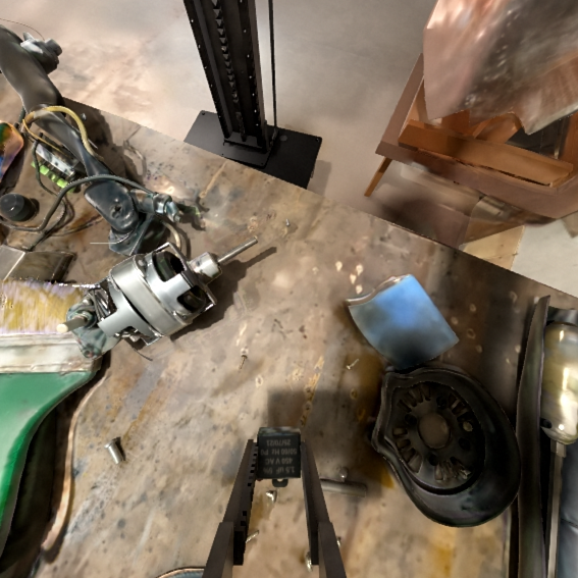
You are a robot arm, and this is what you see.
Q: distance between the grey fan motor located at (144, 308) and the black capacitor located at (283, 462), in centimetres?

~14.9 centimetres

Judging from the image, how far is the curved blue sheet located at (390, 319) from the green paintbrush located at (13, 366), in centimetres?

~36.3 centimetres

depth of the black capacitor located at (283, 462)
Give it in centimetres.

~13.7 centimetres

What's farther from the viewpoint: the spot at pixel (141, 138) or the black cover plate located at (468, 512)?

the spot at pixel (141, 138)

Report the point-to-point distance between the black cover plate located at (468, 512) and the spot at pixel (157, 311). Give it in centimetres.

~31.3 centimetres

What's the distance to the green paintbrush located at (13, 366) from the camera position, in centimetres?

~18.5 centimetres

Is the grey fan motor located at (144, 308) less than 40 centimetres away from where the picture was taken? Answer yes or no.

yes

